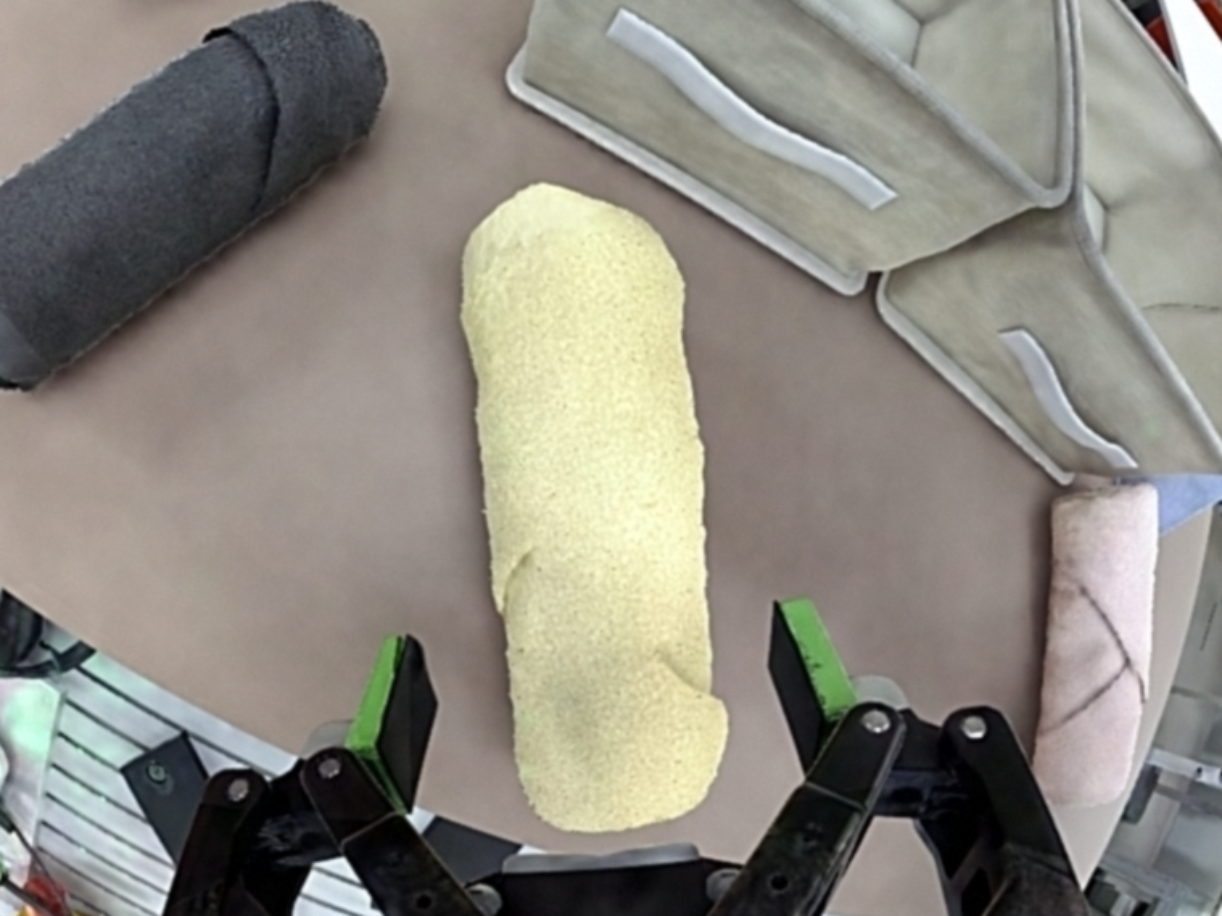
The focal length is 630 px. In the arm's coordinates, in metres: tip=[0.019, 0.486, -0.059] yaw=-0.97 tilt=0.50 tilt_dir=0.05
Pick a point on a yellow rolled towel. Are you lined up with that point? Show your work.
Yellow rolled towel: at (630, 581)
Going straight down, the gripper lands at: (566, 596)
Gap right in the image ≈ 0.021 m
Gap up in the image ≈ 0.002 m
Image right, in the arm's axes = (cos(yaw), sin(yaw)) = (cos(-0.97), sin(-0.97)) = (0.565, -0.825)
Image up, in the arm's axes = (-sin(yaw), cos(yaw)) = (0.825, 0.565)
Move = gap right × image right + gap up × image up = 0.021 × (0.565, -0.825) + 0.002 × (0.825, 0.565) = (0.014, -0.016) m
New position = tip + move = (0.019, 0.486) + (0.014, -0.016) = (0.033, 0.470) m
Length of the move = √(0.014² + (-0.016)²) = 0.021 m
Lined up (within 0.02 m)? 0.021 ≥ 0.02, so no
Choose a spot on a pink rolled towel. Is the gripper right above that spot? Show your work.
Pink rolled towel: at (1100, 676)
Going straight down, the gripper lands at: (566, 596)
Gap right in the image ≈ 0.344 m
Gap up in the image ≈ -0.122 m
Image right, in the arm's axes = (cos(yaw), sin(yaw)) = (cos(-0.97), sin(-0.97)) = (0.565, -0.825)
Image up, in the arm's axes = (-sin(yaw), cos(yaw)) = (0.825, 0.565)
Move = gap right × image right + gap up × image up = 0.344 × (0.565, -0.825) + (-0.122) × (0.825, 0.565) = (0.094, -0.353) m
New position = tip + move = (0.019, 0.486) + (0.094, -0.353) = (0.113, 0.133) m
Length of the move = √(0.094² + (-0.353)²) = 0.365 m
Lined up (within 0.02 m)? 0.365 ≥ 0.02, so no
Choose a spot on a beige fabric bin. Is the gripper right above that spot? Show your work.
Beige fabric bin: at (1081, 343)
Going straight down, the gripper lands at: (566, 596)
Gap right in the image ≈ 0.253 m
Gap up in the image ≈ 0.076 m
Image right, in the arm's axes = (cos(yaw), sin(yaw)) = (cos(-0.97), sin(-0.97)) = (0.565, -0.825)
Image up, in the arm's axes = (-sin(yaw), cos(yaw)) = (0.825, 0.565)
Move = gap right × image right + gap up × image up = 0.253 × (0.565, -0.825) + 0.076 × (0.825, 0.565) = (0.206, -0.166) m
New position = tip + move = (0.019, 0.486) + (0.206, -0.166) = (0.225, 0.320) m
Length of the move = √(0.206² + (-0.166)²) = 0.265 m
Lined up (within 0.02 m)? 0.265 ≥ 0.02, so no
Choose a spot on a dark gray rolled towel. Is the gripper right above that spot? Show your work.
Dark gray rolled towel: at (50, 226)
Going straight down, the gripper lands at: (566, 596)
Gap right in the image ≈ -0.167 m
Gap up in the image ≈ 0.147 m
Image right, in the arm's axes = (cos(yaw), sin(yaw)) = (cos(-0.97), sin(-0.97)) = (0.565, -0.825)
Image up, in the arm's axes = (-sin(yaw), cos(yaw)) = (0.825, 0.565)
Move = gap right × image right + gap up × image up = -0.167 × (0.565, -0.825) + 0.147 × (0.825, 0.565) = (0.027, 0.221) m
New position = tip + move = (0.019, 0.486) + (0.027, 0.221) = (0.046, 0.707) m
Length of the move = √(0.027² + 0.221²) = 0.223 m
Lined up (within 0.02 m)? 0.223 ≥ 0.02, so no
